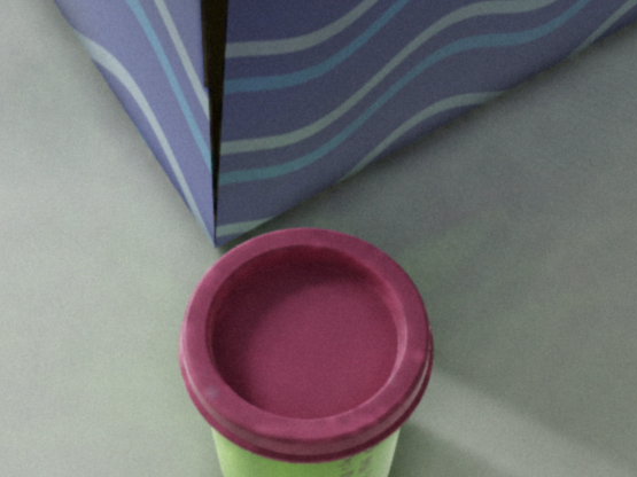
### I want to know how far pixel (626, 242) is from the camera.
around 44.7 cm

### Estimate depth: pixel (439, 223).
around 44.9 cm

### Tell me the distance from the viewpoint to pixel (461, 165).
around 45.9 cm

